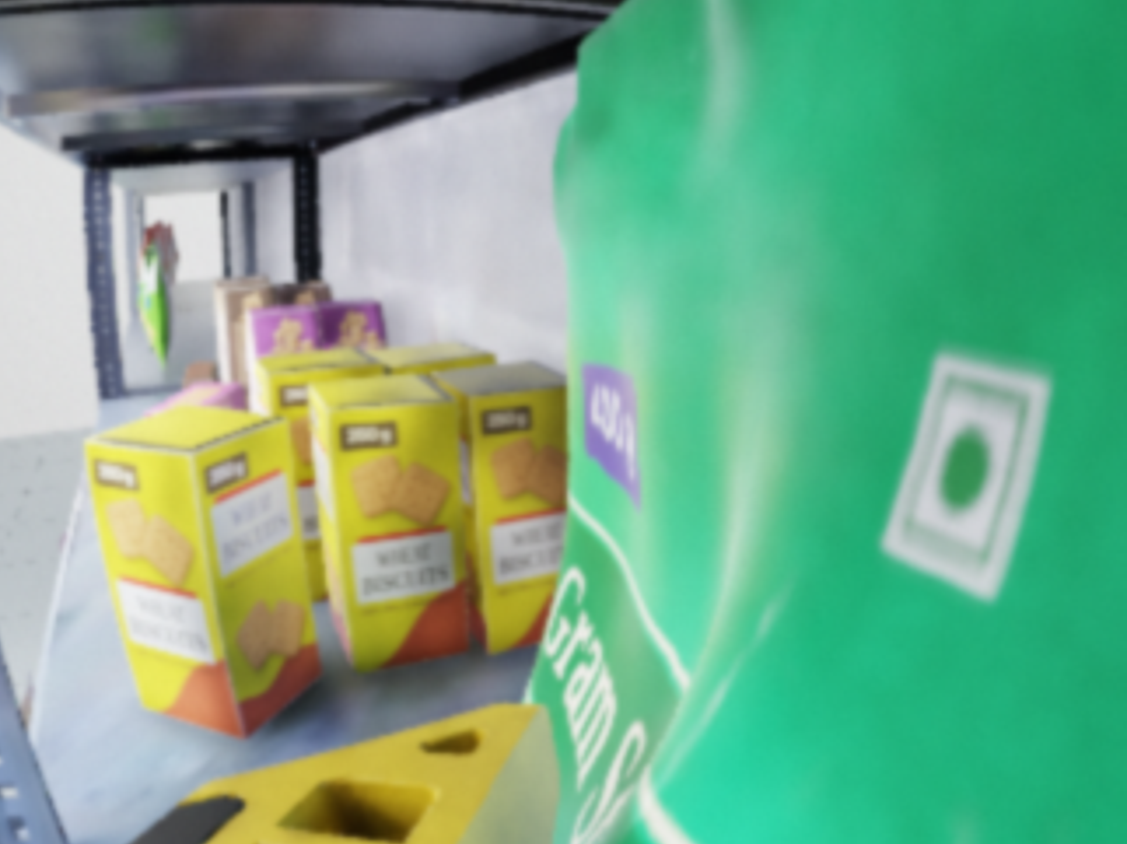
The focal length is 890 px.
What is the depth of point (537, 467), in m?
0.527
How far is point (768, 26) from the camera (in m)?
0.075
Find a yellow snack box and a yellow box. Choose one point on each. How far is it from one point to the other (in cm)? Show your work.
Yellow snack box: pixel (229, 506), depth: about 41.0 cm
Yellow box: pixel (393, 618), depth: about 50.3 cm
Offset in the image plane: about 9.7 cm
Depth offset = 50.3 - 41.0 = 9.3 cm
Total distance = sqrt(offset in the image plane^2 + depth offset^2) = sqrt(9.7^2 + 9.3^2) = 13.4 cm
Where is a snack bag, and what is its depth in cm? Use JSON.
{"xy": [1058, 400], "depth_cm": 3.5}
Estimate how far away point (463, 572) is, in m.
0.522
